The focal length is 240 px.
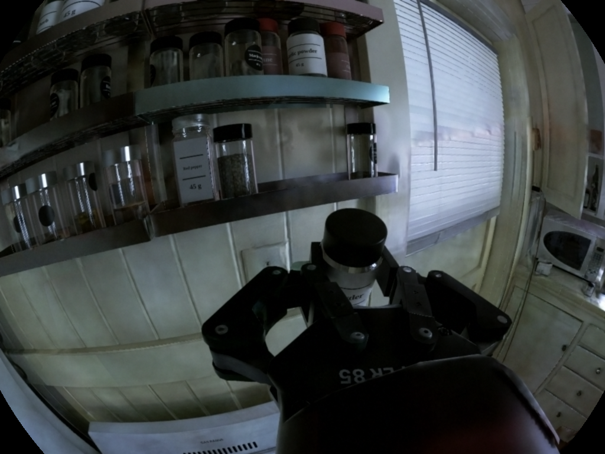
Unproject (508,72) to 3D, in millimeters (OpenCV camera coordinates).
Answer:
(917, -686, 599)

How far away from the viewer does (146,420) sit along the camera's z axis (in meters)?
0.35

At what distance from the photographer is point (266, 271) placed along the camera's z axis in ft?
0.39

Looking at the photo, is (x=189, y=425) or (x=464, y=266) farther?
(x=464, y=266)

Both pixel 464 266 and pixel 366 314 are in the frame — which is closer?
pixel 366 314

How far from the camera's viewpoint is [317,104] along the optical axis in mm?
316

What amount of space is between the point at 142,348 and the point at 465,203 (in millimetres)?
950

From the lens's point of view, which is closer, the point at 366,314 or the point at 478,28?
the point at 366,314

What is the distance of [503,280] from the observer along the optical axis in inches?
34.87

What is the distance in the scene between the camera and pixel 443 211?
633 millimetres

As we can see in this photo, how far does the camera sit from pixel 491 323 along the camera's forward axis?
0.08 meters

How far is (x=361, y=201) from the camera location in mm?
395

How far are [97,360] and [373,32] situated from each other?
0.74 m

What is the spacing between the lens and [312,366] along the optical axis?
2.62 inches

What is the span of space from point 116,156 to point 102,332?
31.2cm

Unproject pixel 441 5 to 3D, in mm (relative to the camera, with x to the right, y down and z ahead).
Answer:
(483, -768, 457)

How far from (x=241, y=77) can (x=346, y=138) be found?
0.20 meters
